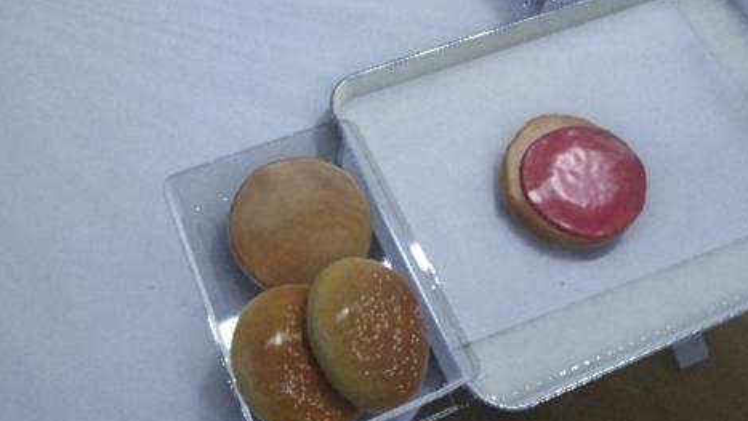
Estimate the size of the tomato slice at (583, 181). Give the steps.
True size ≈ 8.3 cm
Edges: (539, 137), (629, 227)
Size in the image = √((629 − 539)² + (227 − 137)²) = 127 px
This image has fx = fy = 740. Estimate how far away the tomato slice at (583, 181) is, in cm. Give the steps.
Distance from the camera = focal length × true size / size in the image = 740 × 8.3 / 127 = 48.4 cm
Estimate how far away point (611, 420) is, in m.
1.256
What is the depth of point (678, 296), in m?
0.495
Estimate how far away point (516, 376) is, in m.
0.469
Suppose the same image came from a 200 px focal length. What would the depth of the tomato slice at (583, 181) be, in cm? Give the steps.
Distance from the camera = focal length × true size / size in the image = 200 × 8.3 / 127 = 13.1 cm
